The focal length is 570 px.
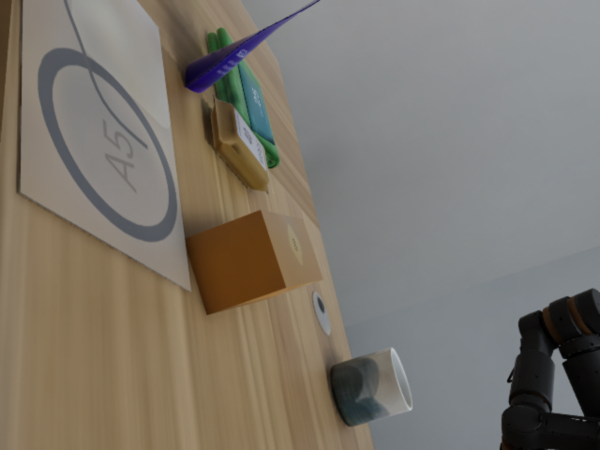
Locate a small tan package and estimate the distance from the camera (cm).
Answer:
(244,157), 70.2 cm

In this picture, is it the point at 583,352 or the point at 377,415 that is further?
the point at 583,352

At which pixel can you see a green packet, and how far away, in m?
(252, 96), 0.827 m

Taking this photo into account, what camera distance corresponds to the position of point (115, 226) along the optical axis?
41.6 centimetres

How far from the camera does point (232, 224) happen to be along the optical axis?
50.8 centimetres

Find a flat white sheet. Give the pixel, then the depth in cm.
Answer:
[107,87], 48.0 cm

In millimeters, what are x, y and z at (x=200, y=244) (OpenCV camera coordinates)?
(-90, 17, 515)

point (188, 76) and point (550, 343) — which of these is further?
point (550, 343)

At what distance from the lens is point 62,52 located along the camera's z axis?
0.43 meters

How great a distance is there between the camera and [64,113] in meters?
0.40

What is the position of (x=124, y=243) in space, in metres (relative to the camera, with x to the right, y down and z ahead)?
(-0.128, 0.013, 0.418)

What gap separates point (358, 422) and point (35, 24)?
2.058 ft

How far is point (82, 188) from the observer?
1.289ft

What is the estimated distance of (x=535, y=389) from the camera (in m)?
1.00

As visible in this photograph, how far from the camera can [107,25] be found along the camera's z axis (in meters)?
0.52

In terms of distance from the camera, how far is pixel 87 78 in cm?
45.4

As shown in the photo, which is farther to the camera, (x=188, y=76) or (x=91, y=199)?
(x=188, y=76)

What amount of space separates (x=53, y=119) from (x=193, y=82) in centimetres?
29.5

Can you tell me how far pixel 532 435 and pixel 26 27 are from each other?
0.84 meters

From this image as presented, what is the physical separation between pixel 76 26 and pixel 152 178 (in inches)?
5.36

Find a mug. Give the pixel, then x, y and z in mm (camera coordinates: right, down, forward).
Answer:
[370,397], at (95, 233, 772)

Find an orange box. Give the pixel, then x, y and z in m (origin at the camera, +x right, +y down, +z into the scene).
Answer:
(238, 259), at (-0.054, 0.030, 0.505)
